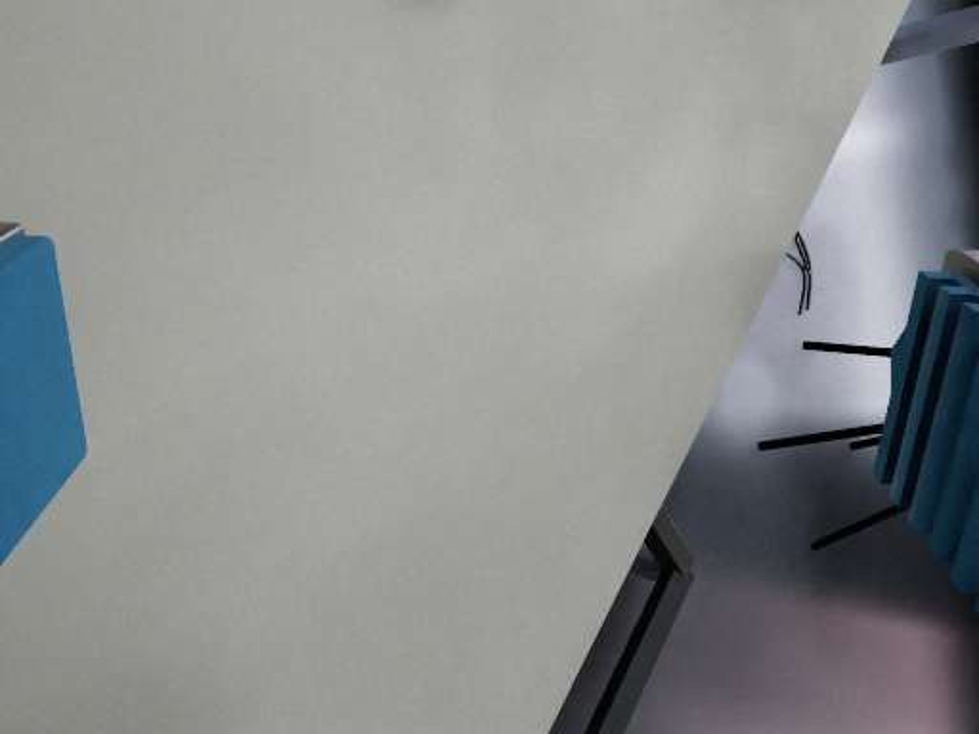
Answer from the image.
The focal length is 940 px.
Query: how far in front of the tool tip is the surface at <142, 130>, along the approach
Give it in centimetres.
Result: 11.9 centimetres forward.
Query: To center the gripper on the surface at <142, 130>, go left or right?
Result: Going by the photo, left.
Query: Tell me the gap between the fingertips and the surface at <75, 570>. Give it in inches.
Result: Around 5.2 inches, I'd say.
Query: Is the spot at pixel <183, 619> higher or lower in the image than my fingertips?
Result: In the image, the spot at pixel <183, 619> appears lower than the fingertips.
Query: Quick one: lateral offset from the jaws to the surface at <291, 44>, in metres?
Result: Approximately 0.045 metres left.
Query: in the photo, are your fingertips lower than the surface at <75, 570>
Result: No.
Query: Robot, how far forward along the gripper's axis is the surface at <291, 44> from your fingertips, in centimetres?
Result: The surface at <291, 44>: 15.4 centimetres.
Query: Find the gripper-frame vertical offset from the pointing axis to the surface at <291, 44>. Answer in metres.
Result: It's 0.013 metres up.
